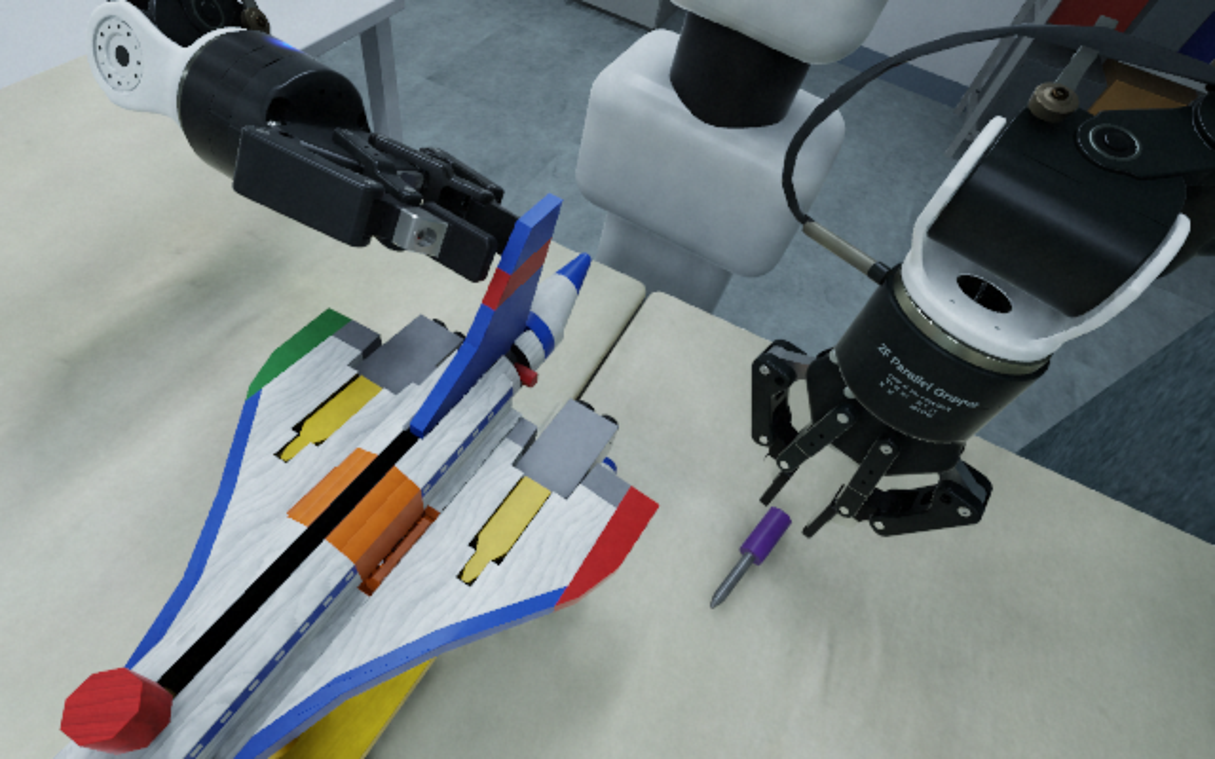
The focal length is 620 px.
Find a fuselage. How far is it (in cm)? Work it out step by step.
Pixel: (291, 600)
Endpoints: (263, 540), (346, 624)
Size in the image = √((346 − 263)² + (624 − 540)²) = 118 px
Physical size ≈ 4.9 cm
Depth = focal length × physical size ÷ size in the image = 620 × 4.9 ÷ 118 = 25.7 cm
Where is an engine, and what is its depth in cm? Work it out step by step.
Pixel: (399, 367)
Endpoints: (281, 460), (445, 326)
Size in the image = √((445 − 281)² + (460 − 326)²) = 212 px
Physical size ≈ 11.8 cm
Depth = focal length × physical size ÷ size in the image = 620 × 11.8 ÷ 212 = 34.5 cm
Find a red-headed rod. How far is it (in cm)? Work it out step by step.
Pixel: (114, 718)
Endpoints: (108, 753), (127, 668)
Size in the image = √((127 − 108)² + (753 − 668)²) = 87 px
Physical size ≈ 2.7 cm
Depth = focal length × physical size ÷ size in the image = 620 × 2.7 ÷ 87 = 19.2 cm
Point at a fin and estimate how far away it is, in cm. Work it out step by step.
Pixel: (538, 222)
Endpoints: (447, 413), (561, 199)
Size in the image = √((561 − 447)² + (413 − 199)²) = 242 px
Physical size ≈ 11.4 cm
Depth = focal length × physical size ÷ size in the image = 620 × 11.4 ÷ 242 = 29.2 cm
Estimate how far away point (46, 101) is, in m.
0.575
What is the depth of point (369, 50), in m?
1.109
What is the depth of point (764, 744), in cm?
36.0
